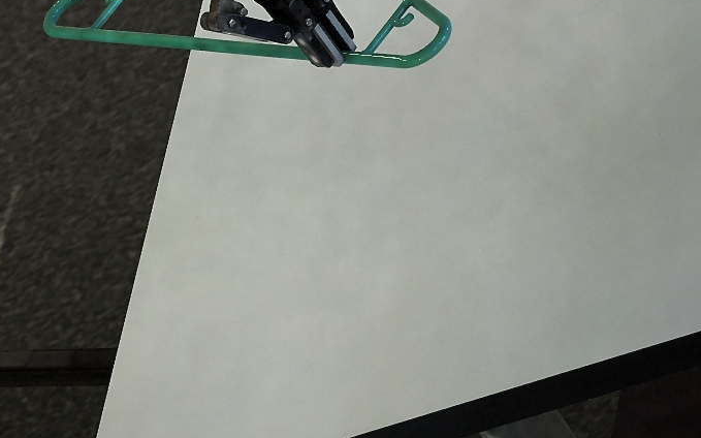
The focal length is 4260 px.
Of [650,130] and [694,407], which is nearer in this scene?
[650,130]

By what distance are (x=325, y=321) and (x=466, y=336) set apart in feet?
0.404

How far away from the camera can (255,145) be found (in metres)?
2.909

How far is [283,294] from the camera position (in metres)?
2.764

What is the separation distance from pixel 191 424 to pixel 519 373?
0.810 feet

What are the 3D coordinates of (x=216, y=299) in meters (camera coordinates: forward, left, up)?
(2.799, 0.088, -0.053)

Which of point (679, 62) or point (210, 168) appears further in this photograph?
point (210, 168)

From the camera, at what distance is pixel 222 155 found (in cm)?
292.1

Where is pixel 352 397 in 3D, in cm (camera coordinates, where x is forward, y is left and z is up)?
(264.6, -0.1, -11.1)

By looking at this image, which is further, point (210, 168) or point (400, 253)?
point (210, 168)

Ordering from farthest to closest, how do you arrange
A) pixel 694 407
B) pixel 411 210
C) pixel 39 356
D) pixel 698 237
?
1. pixel 39 356
2. pixel 694 407
3. pixel 411 210
4. pixel 698 237

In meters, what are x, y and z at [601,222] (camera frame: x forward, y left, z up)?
(2.646, -0.156, -0.002)

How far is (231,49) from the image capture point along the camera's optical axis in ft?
9.332

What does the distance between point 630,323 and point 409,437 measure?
0.519ft

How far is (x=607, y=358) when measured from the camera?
254.4 centimetres

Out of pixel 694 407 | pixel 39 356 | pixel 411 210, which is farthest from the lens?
pixel 39 356

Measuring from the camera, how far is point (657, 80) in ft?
8.941

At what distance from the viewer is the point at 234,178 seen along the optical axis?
113.88 inches

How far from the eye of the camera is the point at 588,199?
2669 mm

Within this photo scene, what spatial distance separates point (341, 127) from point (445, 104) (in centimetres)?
8.3

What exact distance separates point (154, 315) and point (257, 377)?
136 mm

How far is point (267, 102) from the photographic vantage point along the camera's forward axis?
9.646 ft

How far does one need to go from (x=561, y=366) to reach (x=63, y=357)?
142.5 centimetres
